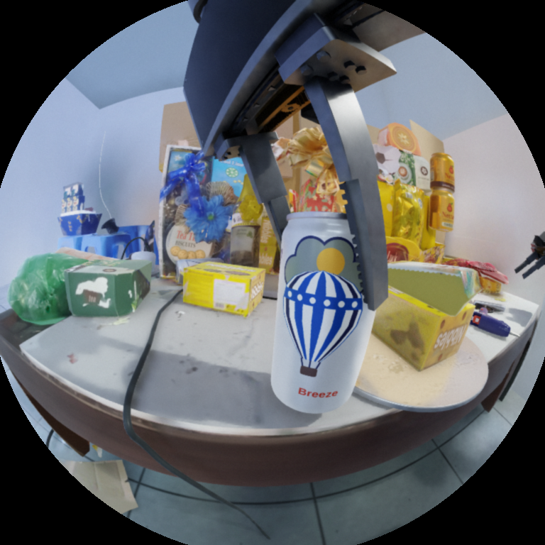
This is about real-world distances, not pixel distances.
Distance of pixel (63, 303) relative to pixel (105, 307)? Roughly 11.8cm
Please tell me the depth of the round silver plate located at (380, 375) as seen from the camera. Roughly 13.7cm
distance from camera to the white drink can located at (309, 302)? Roughly 8.5cm
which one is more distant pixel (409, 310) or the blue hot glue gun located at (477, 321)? The blue hot glue gun located at (477, 321)
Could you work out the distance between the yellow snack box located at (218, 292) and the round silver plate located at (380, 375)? Roughly 23.0cm
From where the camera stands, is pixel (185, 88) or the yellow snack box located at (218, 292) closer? Pixel (185, 88)
